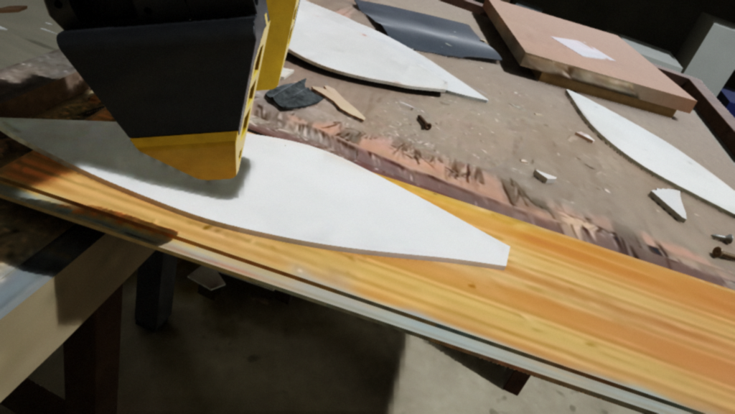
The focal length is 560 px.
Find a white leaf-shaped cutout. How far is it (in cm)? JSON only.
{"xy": [350, 204], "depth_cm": 27.8}
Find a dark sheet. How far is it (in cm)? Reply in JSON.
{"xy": [410, 33], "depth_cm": 59.1}
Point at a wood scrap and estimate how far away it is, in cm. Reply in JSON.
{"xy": [331, 91], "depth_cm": 42.0}
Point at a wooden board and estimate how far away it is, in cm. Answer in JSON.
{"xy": [633, 339], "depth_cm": 24.9}
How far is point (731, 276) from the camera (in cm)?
35.8
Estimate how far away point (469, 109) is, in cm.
47.4
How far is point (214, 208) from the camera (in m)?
0.25
